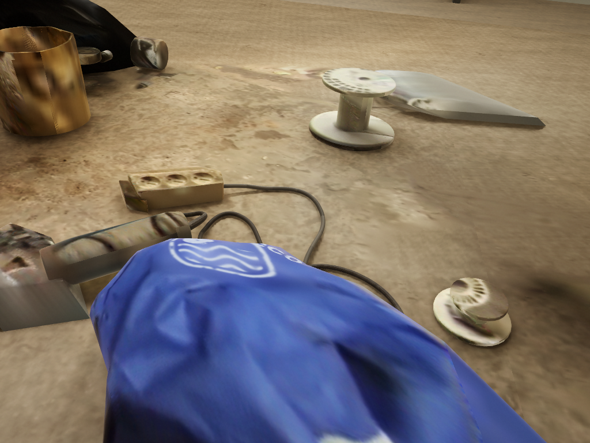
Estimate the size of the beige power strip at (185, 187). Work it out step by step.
Physical size: about 17.1 cm
Endpoints: (121, 194), (223, 183)
Apparent size = sqrt((223 - 121)^2 + (194 - 183)^2) = 103 px
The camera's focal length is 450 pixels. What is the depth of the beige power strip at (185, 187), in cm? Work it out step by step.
Depth = focal length * physical size / apparent size = 450 * 17.1 / 103 = 74.7 cm
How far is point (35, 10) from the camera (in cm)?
113.1
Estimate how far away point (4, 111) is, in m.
0.928
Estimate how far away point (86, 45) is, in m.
1.211
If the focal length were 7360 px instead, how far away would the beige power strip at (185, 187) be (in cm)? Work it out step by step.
Depth = focal length * physical size / apparent size = 7360 * 17.1 / 103 = 1221.9 cm
